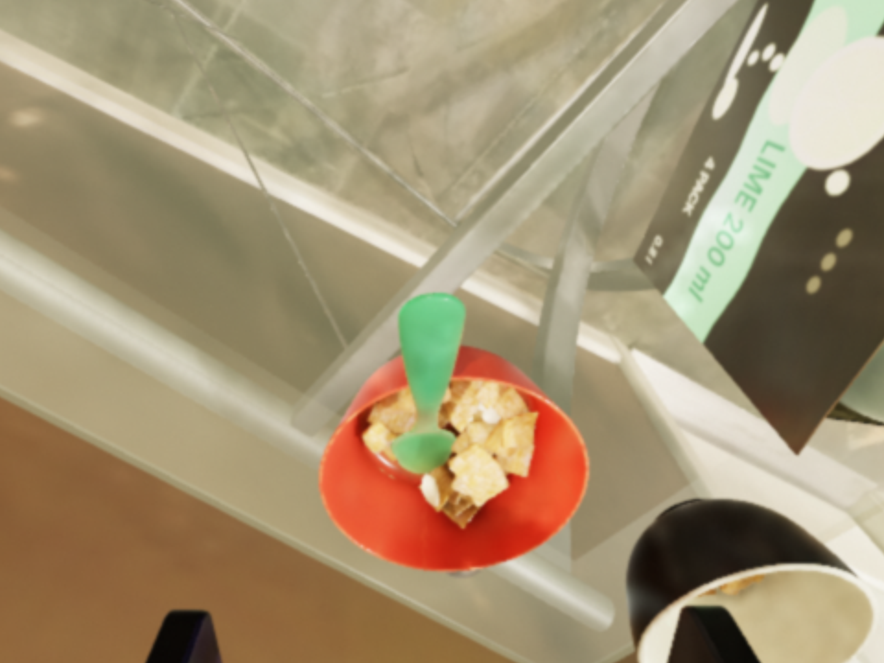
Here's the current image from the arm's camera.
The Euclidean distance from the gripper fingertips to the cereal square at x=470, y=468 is 0.16 m.
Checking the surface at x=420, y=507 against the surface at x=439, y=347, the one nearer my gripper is the surface at x=439, y=347.
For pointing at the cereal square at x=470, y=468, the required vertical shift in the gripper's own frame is down.
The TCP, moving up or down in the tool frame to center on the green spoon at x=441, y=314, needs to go 0.03 m up.
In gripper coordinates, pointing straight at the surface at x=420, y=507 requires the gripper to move down.
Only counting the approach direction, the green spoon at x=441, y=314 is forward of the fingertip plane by 0.08 m.
